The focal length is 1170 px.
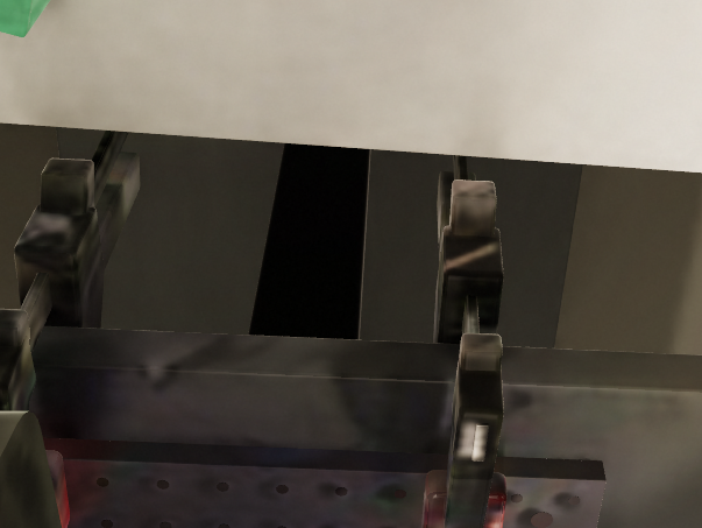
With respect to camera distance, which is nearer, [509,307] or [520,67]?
[520,67]

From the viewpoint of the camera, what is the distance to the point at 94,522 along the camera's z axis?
1.734 feet

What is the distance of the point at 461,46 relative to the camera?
51.5 cm

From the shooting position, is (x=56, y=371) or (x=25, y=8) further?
(x=56, y=371)

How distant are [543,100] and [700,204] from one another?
948mm

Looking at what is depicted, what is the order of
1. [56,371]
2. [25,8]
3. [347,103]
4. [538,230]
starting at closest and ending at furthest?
[25,8] < [56,371] < [347,103] < [538,230]

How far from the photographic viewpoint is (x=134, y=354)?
0.500 m

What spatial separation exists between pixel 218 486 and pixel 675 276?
107.4cm

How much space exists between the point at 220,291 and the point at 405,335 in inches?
8.14

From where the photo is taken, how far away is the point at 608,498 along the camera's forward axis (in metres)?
0.527

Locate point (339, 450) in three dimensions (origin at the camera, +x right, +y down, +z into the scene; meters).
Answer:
(-0.005, 0.081, 0.515)

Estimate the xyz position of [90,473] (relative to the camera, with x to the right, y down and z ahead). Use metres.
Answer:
(-0.110, 0.088, 0.511)

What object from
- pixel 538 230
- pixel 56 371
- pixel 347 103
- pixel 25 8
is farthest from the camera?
pixel 538 230

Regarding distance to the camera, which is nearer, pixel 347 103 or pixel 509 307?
pixel 347 103

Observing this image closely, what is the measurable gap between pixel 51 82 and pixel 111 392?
0.470 feet

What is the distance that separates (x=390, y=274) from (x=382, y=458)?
0.743 meters

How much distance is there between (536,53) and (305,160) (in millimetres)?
429

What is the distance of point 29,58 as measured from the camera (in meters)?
0.529

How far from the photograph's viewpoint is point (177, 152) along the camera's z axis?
1176mm

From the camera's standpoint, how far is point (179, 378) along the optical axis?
0.496 meters

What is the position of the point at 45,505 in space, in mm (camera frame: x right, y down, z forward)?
(-24, 19, 97)

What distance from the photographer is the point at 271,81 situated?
1.736ft

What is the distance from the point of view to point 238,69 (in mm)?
527
